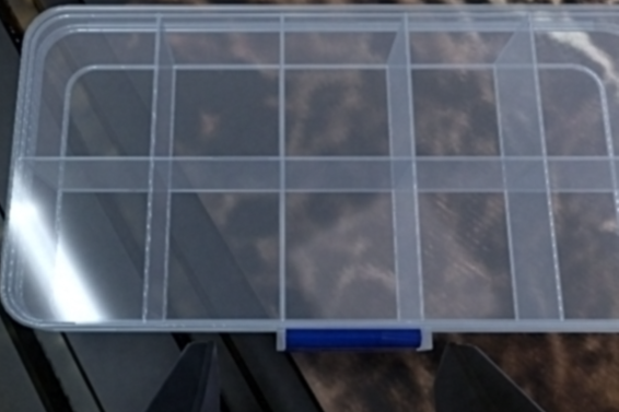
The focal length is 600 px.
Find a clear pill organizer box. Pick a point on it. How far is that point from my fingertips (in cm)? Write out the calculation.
Where the fingertips would meet: at (327, 364), depth ≈ 11.1 cm
Clear pill organizer box: at (478, 220), depth ≈ 11.0 cm
Forward = object depth - fingertip depth = 11.0 - 11.1 = -0.1 cm
Right of the fingertips ≈ 2.7 cm
Down from the fingertips ≈ -2.7 cm
Distance = sqrt(forward^2 + right^2 + down^2) = sqrt((-0.1)^2 + 2.7^2 + (-2.7)^2) = 3.8 cm
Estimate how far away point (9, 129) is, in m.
0.14
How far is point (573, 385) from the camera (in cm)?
12.6
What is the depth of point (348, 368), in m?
0.13
